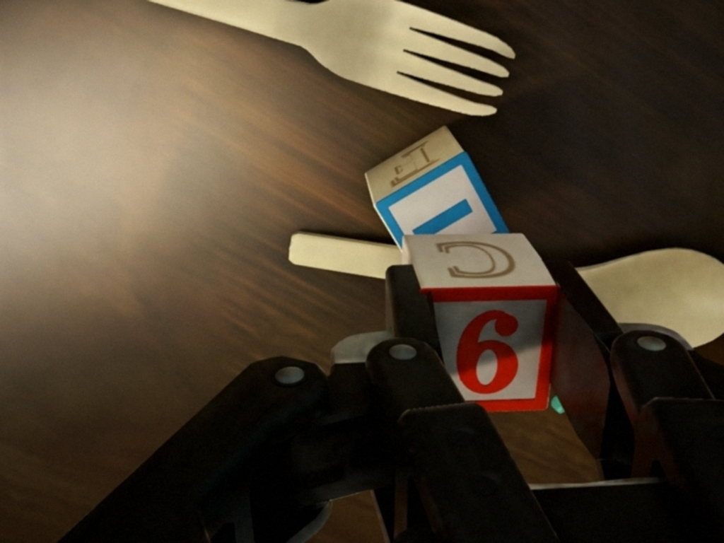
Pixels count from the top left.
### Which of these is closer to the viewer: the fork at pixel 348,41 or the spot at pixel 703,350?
fork at pixel 348,41

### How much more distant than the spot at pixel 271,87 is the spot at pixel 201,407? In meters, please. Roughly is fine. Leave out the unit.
0.04

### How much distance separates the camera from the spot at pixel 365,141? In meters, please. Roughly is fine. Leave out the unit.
0.24

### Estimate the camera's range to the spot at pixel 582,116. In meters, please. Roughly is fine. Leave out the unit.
0.24

